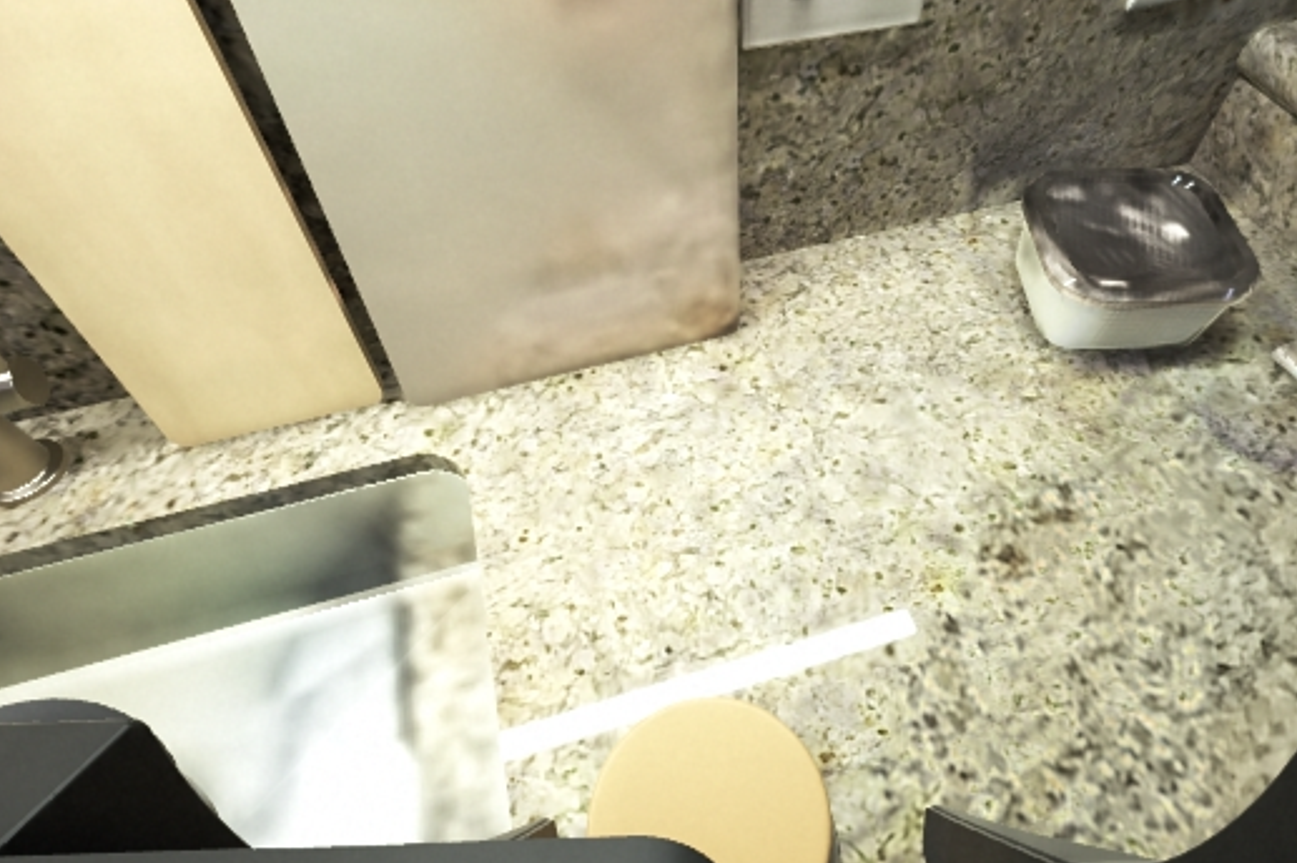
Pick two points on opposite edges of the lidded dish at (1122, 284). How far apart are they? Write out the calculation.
True size ≈ 13.3 cm
Edge pixels: (1138, 168), (1138, 348)
Apparent size = 348 − 168 = 180 px
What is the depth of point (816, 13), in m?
0.44
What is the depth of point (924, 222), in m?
0.61
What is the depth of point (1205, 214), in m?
0.51
